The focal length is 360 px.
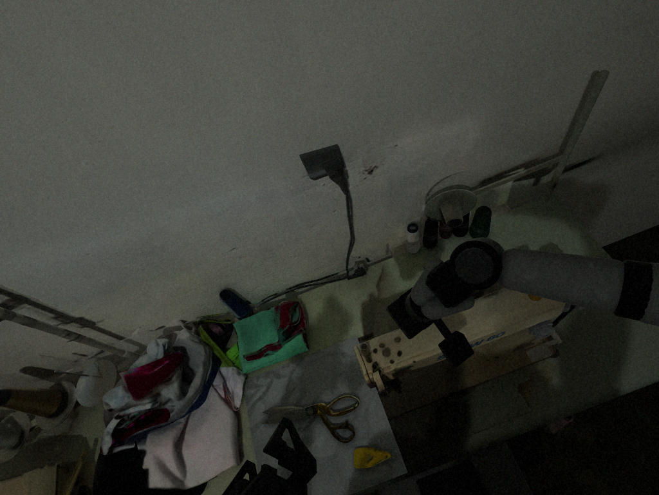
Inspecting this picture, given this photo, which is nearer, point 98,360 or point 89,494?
point 89,494

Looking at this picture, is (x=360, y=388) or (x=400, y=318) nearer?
(x=400, y=318)

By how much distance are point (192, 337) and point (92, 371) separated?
0.312 meters

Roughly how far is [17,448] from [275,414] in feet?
2.299

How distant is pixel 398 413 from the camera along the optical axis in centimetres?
86.6

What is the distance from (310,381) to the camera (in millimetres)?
945

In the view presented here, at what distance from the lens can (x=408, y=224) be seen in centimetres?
98.4

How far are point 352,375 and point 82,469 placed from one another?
2.429ft

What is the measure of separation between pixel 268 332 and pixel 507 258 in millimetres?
726

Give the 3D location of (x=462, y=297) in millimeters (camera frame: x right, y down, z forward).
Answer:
(182, 68, 500)

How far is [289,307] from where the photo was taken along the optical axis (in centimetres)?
101.3

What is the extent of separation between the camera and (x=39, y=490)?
843 mm

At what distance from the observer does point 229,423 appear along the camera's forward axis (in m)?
0.907

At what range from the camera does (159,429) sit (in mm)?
888

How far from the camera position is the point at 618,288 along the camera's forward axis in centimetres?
38.6

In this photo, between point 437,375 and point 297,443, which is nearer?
point 297,443

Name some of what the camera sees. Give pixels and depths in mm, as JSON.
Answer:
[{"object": "thread stand", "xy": [469, 199], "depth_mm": 893}, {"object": "crumpled cloth", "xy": [182, 390], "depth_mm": 895}, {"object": "white thread spool", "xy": [410, 240], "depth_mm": 1011}, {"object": "mint green box", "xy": [256, 353], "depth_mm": 1000}, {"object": "pale pink cloth", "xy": [161, 453], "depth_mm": 857}]

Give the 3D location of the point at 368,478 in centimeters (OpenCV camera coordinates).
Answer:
(8.7, 51.5, 81.3)
